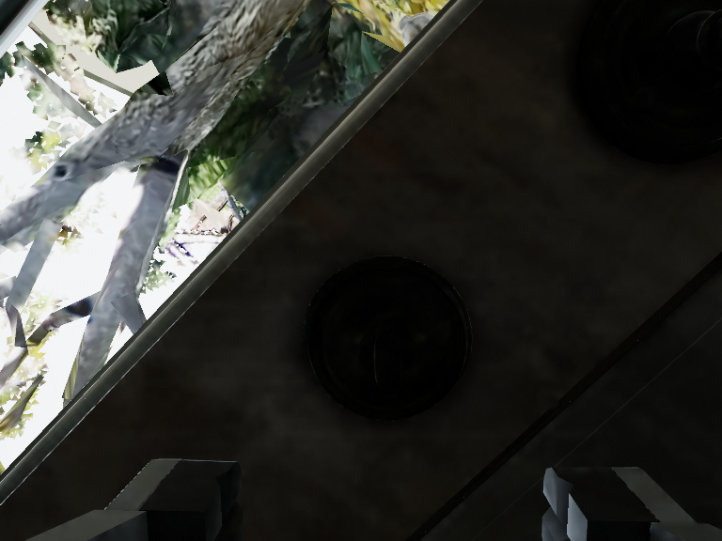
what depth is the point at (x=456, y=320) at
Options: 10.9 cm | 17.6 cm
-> 17.6 cm
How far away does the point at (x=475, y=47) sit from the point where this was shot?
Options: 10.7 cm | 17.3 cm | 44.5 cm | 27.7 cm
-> 17.3 cm
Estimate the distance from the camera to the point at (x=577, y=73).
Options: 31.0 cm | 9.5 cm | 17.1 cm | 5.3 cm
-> 17.1 cm
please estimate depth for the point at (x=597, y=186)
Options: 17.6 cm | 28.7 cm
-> 17.6 cm
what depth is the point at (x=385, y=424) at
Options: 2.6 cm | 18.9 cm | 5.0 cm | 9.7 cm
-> 18.9 cm
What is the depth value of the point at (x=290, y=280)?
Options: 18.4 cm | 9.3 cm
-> 18.4 cm
